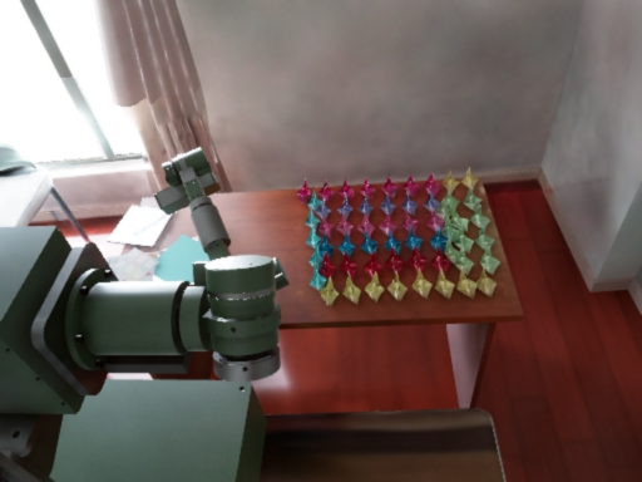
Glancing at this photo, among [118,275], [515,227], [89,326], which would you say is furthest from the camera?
[515,227]

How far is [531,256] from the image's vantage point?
2225 millimetres

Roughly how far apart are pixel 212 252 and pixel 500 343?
1.335m

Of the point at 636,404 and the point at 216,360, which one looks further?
the point at 636,404

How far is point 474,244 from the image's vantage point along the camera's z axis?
4.360 ft

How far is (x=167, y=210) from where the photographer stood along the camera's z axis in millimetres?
1305

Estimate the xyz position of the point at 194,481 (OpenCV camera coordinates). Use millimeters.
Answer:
(-246, 468, 998)

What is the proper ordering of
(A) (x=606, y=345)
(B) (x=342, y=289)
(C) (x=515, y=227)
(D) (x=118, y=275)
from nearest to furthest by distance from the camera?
(B) (x=342, y=289) → (D) (x=118, y=275) → (A) (x=606, y=345) → (C) (x=515, y=227)

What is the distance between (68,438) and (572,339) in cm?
171.2

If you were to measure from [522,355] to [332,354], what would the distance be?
71.0 cm

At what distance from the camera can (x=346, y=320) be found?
120.9 centimetres

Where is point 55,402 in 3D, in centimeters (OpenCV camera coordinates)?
(-34.6, 21.0, 66.8)

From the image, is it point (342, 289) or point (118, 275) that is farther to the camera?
point (118, 275)

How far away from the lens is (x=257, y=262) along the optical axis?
619mm

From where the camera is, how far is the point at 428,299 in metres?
1.226

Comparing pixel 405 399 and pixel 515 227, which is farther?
pixel 515 227

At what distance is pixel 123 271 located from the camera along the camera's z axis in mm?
1374

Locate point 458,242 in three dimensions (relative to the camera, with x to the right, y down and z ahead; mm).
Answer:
(355, 5, 1325)

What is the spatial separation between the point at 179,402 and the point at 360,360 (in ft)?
3.195

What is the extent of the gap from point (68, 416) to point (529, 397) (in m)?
1.465

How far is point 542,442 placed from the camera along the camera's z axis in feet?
5.549

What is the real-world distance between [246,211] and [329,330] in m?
0.768

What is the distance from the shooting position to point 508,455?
167.6 centimetres
